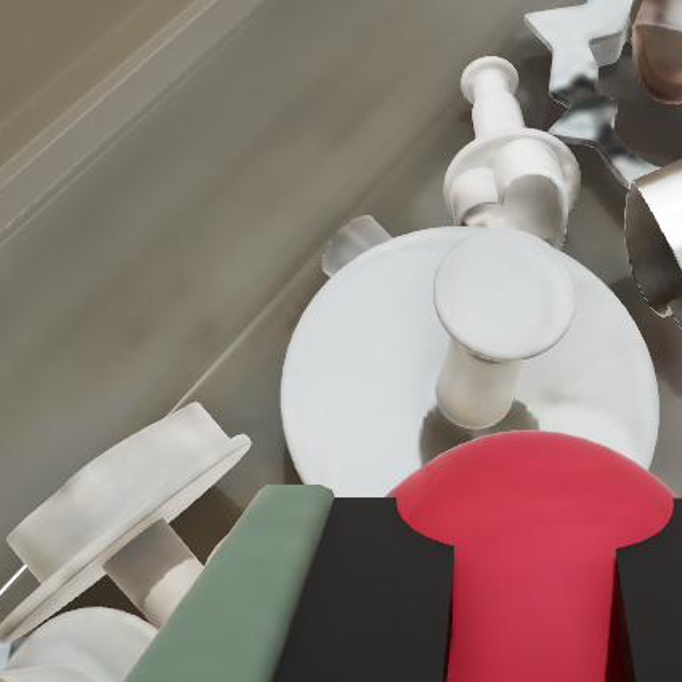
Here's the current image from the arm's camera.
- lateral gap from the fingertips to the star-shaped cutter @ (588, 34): 1.1 centimetres right
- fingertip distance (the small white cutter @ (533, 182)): 13.8 centimetres
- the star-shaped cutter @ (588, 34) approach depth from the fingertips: 17.4 centimetres
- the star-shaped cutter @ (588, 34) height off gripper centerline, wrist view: 2.7 centimetres up
